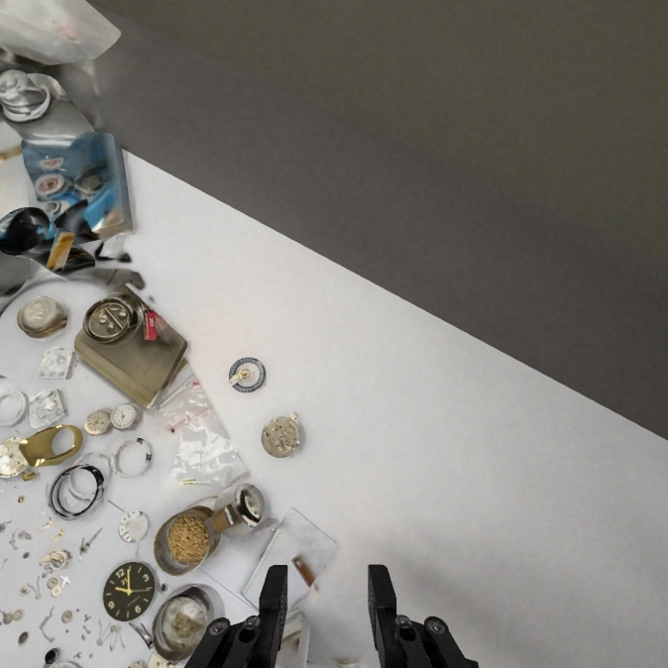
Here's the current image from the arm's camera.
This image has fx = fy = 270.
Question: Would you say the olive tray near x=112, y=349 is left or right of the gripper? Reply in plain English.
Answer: From what I can see, left.

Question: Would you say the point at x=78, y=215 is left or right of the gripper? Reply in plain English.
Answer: From what I can see, left.

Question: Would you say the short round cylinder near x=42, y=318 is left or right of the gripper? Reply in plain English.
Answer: From what I can see, left.

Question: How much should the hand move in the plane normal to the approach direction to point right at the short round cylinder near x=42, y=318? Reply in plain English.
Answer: Shift 20.5 cm left and 13.0 cm up.

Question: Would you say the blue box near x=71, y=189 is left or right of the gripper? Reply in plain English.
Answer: From what I can see, left.

